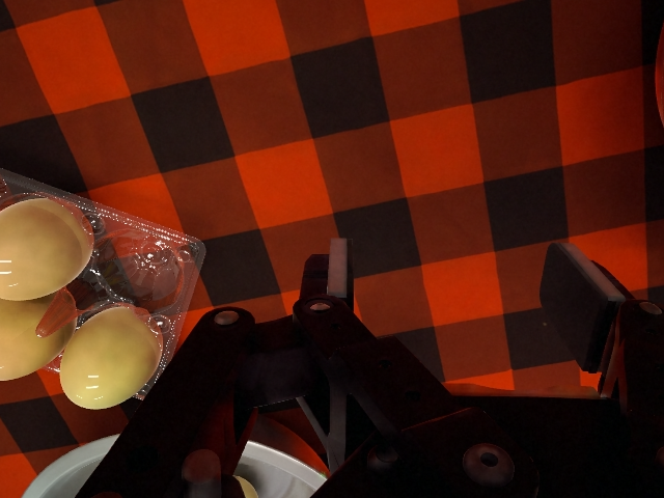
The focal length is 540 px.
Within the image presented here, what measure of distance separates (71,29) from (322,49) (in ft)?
0.382

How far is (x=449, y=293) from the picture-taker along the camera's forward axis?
0.300 meters

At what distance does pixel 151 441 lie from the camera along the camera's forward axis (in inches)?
3.27

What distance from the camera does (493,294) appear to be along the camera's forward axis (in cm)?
29.9

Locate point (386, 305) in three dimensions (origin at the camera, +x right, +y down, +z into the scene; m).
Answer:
(0.031, 0.032, 0.306)

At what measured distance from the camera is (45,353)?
0.271 metres

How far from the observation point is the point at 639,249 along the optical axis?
28.3 centimetres

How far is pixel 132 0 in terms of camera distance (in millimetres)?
249

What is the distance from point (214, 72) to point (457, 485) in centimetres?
23.5

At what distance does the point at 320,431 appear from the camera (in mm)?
114

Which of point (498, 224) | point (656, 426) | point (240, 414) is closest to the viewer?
point (656, 426)

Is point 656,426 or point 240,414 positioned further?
point 240,414

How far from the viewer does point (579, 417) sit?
0.090 metres

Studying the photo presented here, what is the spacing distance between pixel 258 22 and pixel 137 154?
0.296 feet

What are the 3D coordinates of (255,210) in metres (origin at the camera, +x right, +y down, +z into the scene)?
(-0.040, -0.020, 0.287)

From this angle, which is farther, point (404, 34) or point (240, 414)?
point (404, 34)

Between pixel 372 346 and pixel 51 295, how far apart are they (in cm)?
23.7
